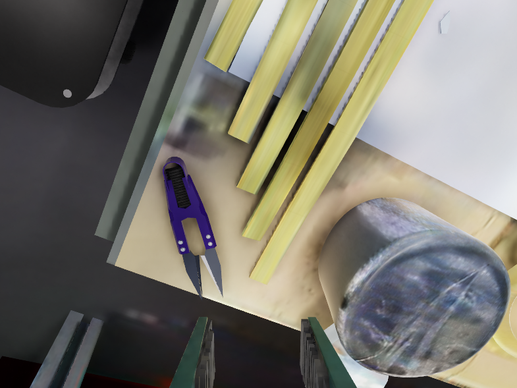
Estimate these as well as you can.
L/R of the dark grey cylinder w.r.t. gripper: Right.
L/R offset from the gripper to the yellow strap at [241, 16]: Left 0.3in.
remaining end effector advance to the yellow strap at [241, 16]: 1.9in.
